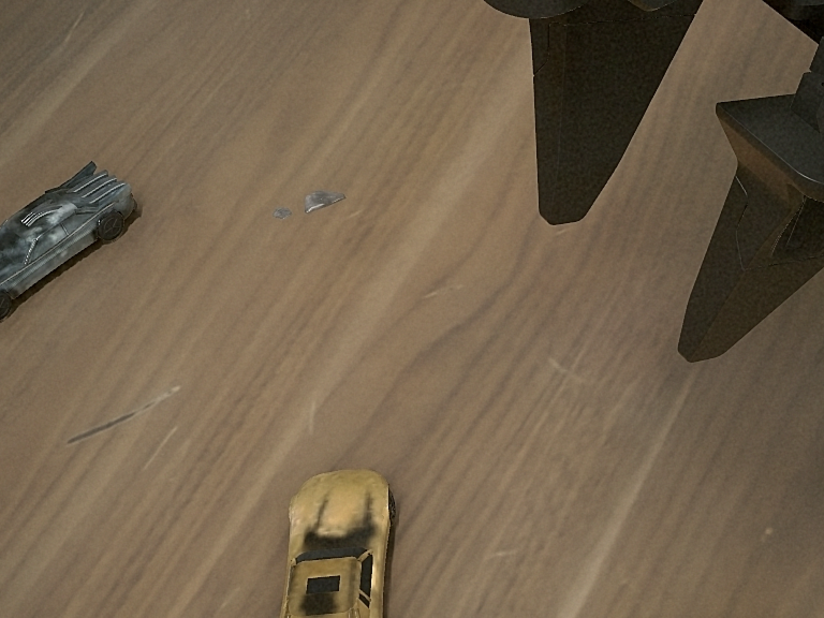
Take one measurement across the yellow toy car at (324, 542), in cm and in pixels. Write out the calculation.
Physical size ≈ 2.7 cm
Edges: (289, 540), (386, 548)
Size in the image = √((386 - 289)² + (548 - 540)²) = 97 px
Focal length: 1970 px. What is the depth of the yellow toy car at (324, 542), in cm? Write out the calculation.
Distance from the camera = focal length × physical size / size in the image = 1970 × 2.7 / 97 = 54.8 cm
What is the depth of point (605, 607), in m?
0.525
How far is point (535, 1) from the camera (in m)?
0.332
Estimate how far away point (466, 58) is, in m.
0.715
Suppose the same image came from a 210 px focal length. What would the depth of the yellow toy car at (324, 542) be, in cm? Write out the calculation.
Distance from the camera = focal length × physical size / size in the image = 210 × 2.7 / 97 = 5.8 cm
